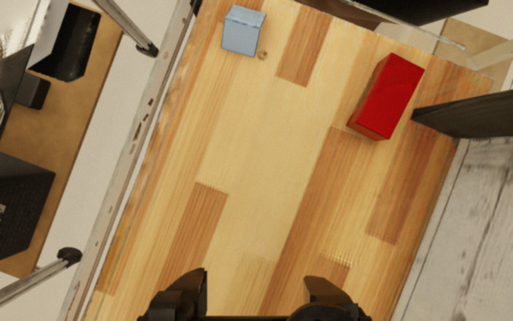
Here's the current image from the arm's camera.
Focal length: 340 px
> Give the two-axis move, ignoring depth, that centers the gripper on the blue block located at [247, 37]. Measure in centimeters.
left by 0.7 cm, up by 16.9 cm
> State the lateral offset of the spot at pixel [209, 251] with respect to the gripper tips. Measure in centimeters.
left by 3.9 cm
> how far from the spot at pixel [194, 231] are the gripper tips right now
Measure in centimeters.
11.6 cm
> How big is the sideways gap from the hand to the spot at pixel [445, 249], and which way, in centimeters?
right by 14.3 cm
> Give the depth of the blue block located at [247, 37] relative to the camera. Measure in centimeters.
27.2 cm
